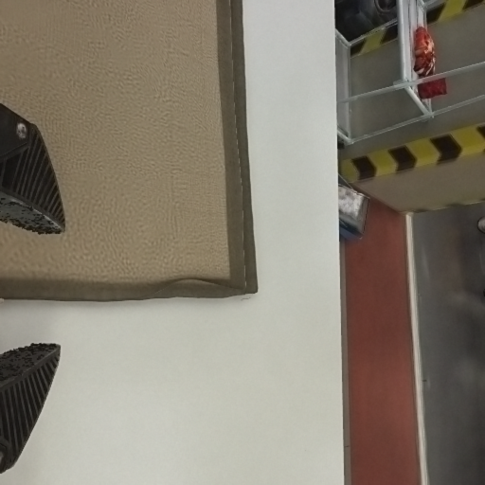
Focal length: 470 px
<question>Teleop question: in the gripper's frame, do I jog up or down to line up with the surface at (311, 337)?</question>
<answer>down</answer>
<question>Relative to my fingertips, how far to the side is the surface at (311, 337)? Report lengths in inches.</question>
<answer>4.8 in to the right</answer>
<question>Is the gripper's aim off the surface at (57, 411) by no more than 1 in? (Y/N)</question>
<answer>N</answer>
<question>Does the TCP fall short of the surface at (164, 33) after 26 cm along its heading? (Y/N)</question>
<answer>N</answer>
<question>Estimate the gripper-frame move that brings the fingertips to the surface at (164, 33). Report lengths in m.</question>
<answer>0.015 m to the right, then 0.178 m up, then 0.119 m forward</answer>
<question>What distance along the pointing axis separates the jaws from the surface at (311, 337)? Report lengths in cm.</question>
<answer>25.4 cm</answer>
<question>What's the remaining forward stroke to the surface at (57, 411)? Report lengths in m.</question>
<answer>0.052 m</answer>
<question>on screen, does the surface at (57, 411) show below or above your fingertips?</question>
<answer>below</answer>
